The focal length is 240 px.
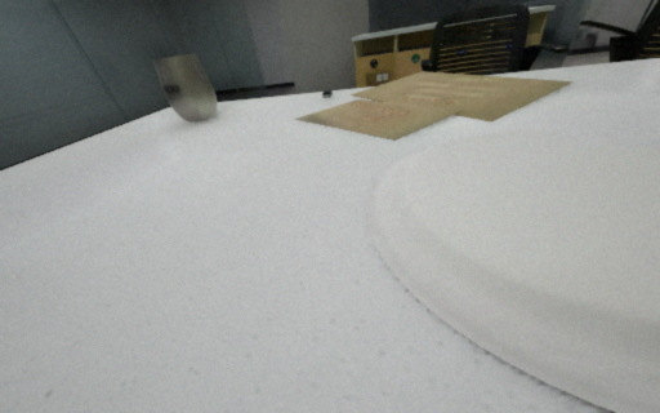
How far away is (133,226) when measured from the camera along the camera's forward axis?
20.1 centimetres

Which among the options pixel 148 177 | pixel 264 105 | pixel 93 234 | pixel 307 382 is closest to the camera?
pixel 307 382

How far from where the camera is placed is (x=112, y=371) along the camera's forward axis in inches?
4.22

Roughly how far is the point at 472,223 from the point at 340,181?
11.5 centimetres

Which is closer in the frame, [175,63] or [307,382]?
[307,382]

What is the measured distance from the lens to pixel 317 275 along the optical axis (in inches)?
5.27

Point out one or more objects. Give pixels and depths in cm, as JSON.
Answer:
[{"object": "metal mug", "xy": [192, 103], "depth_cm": 44.3}, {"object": "black seat", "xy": [429, 66], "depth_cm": 113.1}, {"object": "brown paper packet", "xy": [514, 92], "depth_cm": 33.9}]

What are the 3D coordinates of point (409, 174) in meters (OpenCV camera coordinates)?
(0.058, -0.023, 0.172)

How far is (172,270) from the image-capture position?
153 millimetres

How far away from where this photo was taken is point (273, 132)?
1.164 feet

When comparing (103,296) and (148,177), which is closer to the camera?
(103,296)

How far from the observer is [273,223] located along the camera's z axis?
0.18 metres

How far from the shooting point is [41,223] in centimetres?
22.7

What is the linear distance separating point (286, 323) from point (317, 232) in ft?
0.21

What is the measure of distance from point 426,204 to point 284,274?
0.09m

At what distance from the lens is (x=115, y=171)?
12.42 inches

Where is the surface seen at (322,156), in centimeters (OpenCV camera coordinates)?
(-0.8, -5.5, 26.1)

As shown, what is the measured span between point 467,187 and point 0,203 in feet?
1.64
